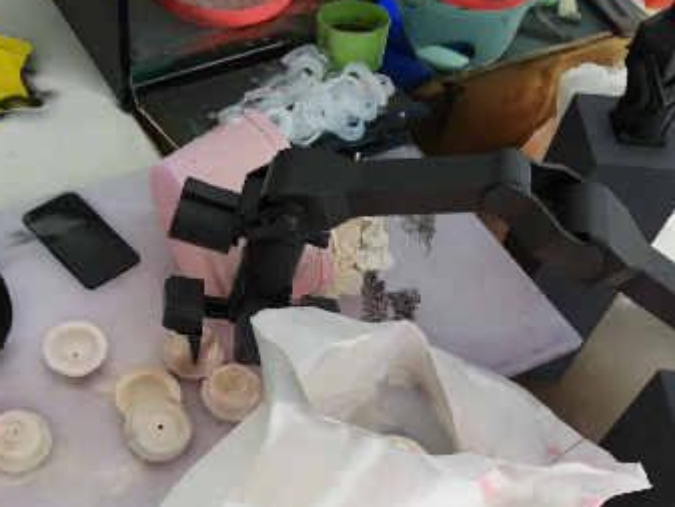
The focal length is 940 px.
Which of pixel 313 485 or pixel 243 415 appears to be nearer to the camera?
pixel 313 485

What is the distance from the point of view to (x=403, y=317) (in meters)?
1.15

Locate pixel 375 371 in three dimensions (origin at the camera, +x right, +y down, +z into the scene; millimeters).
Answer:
(39, 124, 989)

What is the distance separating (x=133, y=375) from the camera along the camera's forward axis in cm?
102.0

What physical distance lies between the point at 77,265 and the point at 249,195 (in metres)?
0.35

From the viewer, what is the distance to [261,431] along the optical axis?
82.9 centimetres

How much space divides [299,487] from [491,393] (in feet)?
0.96

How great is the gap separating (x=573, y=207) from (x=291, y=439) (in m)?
0.31

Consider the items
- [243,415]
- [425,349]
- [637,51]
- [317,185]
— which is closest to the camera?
[317,185]

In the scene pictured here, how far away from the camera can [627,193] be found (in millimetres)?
1321

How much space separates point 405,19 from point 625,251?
2.565 ft

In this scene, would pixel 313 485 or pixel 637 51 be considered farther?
pixel 637 51

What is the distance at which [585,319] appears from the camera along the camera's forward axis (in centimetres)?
153.2

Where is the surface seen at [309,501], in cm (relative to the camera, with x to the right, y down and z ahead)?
(-2.2, 20.2, 75.5)

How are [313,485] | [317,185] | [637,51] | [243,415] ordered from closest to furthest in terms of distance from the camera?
[313,485] < [317,185] < [243,415] < [637,51]

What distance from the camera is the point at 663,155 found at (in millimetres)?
1308

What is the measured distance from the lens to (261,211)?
0.85m

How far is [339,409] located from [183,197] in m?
0.29

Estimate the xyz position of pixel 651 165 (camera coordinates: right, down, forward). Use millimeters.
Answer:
(404, -111, 1290)

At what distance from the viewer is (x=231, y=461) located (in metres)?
0.81

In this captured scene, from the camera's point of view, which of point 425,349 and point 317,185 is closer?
point 317,185

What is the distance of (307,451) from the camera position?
769 mm

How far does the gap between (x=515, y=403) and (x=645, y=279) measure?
0.658 ft
